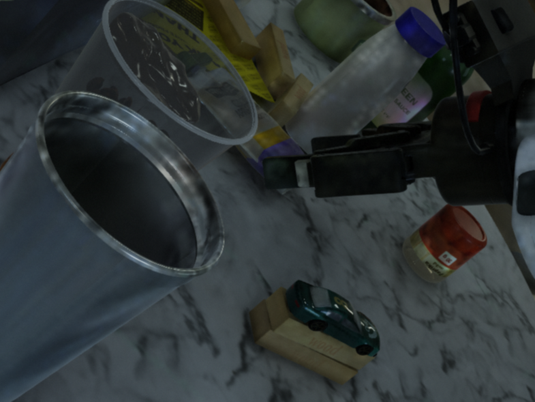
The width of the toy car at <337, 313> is 24 millimeters.
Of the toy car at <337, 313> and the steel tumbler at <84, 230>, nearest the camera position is the steel tumbler.
